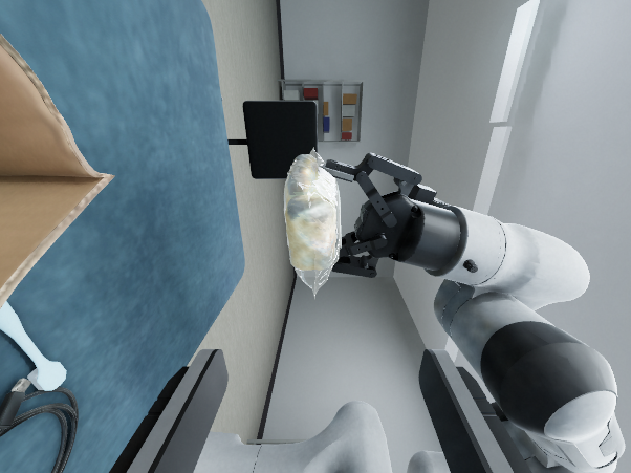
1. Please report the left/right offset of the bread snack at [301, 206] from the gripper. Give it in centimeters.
Left: 1.9 centimeters
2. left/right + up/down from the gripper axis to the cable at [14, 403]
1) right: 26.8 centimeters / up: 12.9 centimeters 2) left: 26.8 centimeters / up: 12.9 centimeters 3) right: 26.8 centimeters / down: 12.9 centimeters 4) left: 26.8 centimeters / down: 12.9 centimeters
4
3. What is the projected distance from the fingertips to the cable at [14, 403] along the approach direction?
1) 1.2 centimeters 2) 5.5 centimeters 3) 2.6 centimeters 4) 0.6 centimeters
2
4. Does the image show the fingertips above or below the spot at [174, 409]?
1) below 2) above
2
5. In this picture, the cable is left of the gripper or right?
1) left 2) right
1
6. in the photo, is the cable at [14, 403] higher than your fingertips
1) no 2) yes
1
